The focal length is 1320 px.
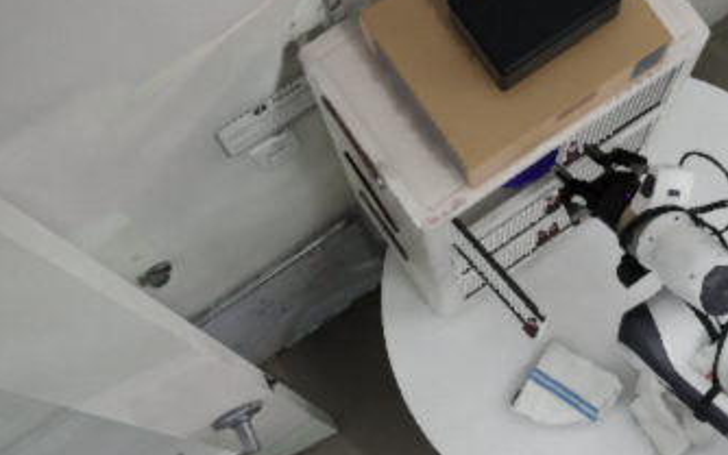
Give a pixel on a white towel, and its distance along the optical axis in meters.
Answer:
(561, 399), 2.409 meters

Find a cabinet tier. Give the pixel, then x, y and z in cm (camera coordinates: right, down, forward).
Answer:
(631, 109), at (38.4, -17.0, 188.0)

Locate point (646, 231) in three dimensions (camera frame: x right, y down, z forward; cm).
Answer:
(35.8, 0.5, 165.1)

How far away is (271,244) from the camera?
2.59 metres

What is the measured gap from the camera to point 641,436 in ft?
7.92

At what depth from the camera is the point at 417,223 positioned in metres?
1.70

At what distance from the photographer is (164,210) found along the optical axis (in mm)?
2072

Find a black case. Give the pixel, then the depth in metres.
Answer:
(506, 31), 1.566 metres

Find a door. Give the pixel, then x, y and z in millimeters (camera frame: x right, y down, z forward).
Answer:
[46, 425], at (-413, 260, 1764)

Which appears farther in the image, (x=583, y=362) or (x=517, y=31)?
(x=583, y=362)

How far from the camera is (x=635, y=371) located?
2442 millimetres

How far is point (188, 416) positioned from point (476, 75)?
2.509 ft

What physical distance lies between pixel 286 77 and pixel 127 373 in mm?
515

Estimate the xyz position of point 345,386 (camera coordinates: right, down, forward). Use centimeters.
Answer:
(-4.5, 38.9, 322.8)

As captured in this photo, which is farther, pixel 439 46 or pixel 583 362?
pixel 583 362

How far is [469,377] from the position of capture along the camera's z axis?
2.47m

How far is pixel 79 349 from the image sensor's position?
1.41 meters

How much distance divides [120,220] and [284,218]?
1.752ft

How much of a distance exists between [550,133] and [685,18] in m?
0.25

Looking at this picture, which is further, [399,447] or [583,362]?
[399,447]

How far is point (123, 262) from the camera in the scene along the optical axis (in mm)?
2167
